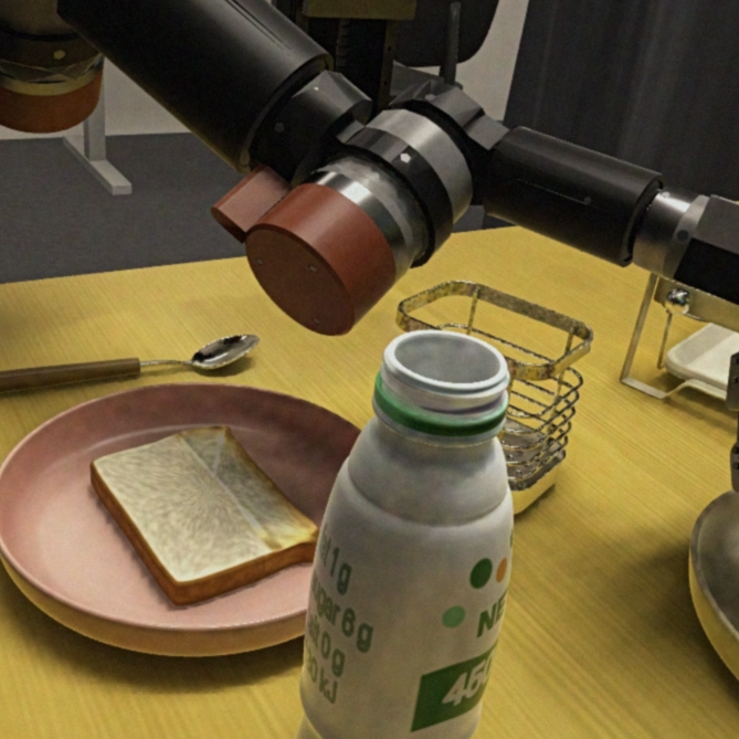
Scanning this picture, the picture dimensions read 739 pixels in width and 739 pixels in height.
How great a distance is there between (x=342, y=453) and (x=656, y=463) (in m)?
0.21

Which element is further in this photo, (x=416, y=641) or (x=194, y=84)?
(x=194, y=84)

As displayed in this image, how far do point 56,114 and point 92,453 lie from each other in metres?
0.22

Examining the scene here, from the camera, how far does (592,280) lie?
0.88 meters

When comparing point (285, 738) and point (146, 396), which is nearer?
point (285, 738)

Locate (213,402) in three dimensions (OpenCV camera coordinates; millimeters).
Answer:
(-97, 21, 564)

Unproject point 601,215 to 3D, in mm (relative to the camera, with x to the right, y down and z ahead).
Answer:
(108, -71, 424)

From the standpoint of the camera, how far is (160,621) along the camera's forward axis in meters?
0.42

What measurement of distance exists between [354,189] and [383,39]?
2.386 feet

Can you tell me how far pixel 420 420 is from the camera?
254mm

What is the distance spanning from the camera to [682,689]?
1.398ft

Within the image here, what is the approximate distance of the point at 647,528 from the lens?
534 mm

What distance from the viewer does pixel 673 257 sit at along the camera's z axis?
414mm

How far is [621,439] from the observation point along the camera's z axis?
0.62 meters

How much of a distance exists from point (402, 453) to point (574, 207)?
0.21 m

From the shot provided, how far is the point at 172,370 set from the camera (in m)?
0.64

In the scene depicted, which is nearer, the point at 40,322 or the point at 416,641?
the point at 416,641
